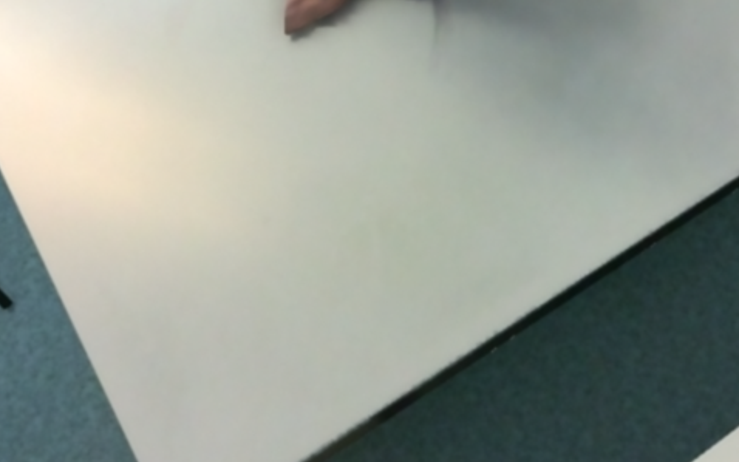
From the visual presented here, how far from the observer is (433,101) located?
252mm

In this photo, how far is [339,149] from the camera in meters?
0.25

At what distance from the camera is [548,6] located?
26.2 centimetres

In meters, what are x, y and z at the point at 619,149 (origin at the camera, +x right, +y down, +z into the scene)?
(0.096, -0.032, 0.244)

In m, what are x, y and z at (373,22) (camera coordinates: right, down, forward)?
(0.002, -0.085, 0.263)

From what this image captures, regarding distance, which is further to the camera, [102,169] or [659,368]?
[659,368]

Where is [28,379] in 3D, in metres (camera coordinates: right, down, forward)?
(-0.481, 0.208, 0.977)

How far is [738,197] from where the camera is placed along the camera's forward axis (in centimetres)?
101.4

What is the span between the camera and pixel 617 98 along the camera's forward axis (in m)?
0.25

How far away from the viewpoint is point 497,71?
0.26 meters

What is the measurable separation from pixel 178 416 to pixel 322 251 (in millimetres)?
72

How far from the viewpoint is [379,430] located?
3.080 ft

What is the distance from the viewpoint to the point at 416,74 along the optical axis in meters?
0.26

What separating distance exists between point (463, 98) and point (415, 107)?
0.063ft

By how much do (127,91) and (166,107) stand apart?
17 millimetres

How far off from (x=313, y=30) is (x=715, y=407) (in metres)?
0.91

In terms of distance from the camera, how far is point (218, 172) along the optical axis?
247mm

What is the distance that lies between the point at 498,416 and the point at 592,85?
2.502 ft

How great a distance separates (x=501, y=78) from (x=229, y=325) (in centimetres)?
13.8
